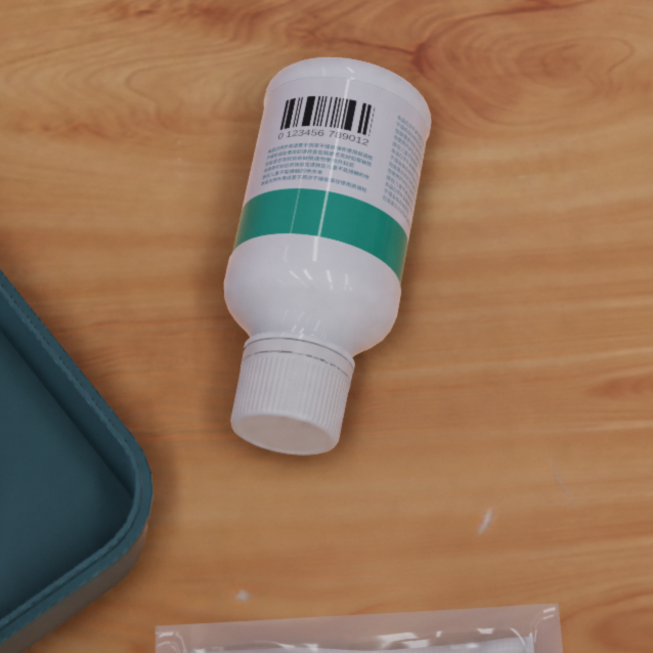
the white bottle at (355, 183) est. width = 43 millimetres
the white bottle at (355, 183) longest visible dimension = 77 millimetres
